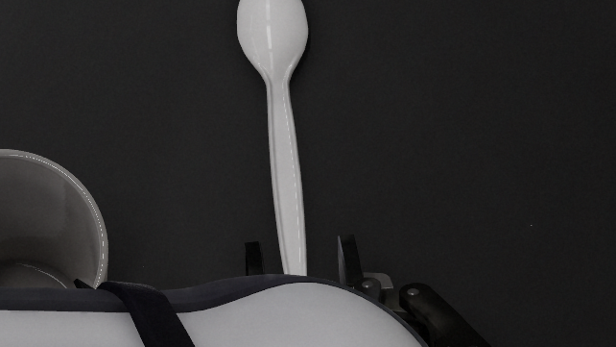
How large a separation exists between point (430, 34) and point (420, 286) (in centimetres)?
16.3

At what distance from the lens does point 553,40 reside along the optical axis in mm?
1349

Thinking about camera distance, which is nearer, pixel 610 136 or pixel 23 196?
pixel 23 196

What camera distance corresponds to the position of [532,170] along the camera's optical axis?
4.365ft

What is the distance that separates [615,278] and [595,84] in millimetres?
89

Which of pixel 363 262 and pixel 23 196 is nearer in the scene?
pixel 23 196

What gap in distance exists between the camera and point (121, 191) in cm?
132.2

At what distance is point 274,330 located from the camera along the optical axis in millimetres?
933

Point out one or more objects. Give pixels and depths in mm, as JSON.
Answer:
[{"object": "white spoon", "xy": [280, 11], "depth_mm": 1337}]

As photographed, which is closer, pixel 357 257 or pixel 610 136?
pixel 357 257

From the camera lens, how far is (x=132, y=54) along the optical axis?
1341mm

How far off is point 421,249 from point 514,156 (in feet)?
0.196

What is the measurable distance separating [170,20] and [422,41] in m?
0.112

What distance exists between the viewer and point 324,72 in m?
1.341

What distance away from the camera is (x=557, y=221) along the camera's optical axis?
1.324m

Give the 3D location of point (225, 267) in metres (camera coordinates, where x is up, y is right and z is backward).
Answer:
(-0.041, -0.035, -1.313)

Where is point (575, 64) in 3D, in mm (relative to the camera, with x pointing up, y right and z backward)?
(48, 118, -1346)

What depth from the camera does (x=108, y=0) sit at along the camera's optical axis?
4.425 ft
